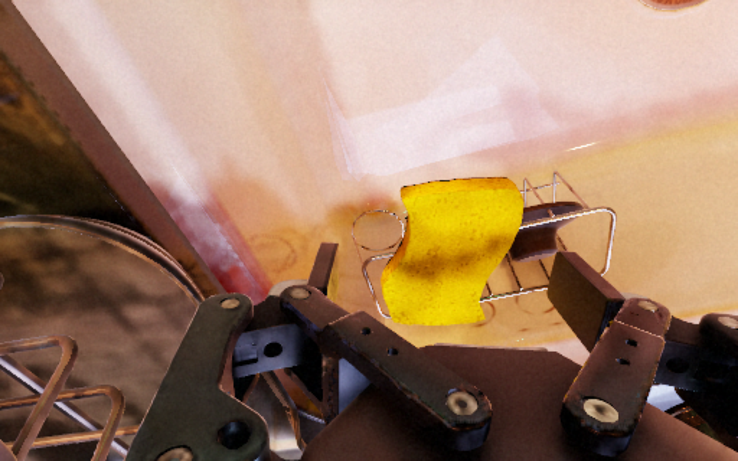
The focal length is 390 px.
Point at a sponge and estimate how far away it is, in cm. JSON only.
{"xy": [443, 221], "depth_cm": 23.7}
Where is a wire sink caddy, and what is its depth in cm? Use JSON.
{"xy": [547, 221], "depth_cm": 25.9}
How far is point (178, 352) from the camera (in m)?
0.090
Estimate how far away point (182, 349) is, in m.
0.091
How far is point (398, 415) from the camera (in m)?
0.078
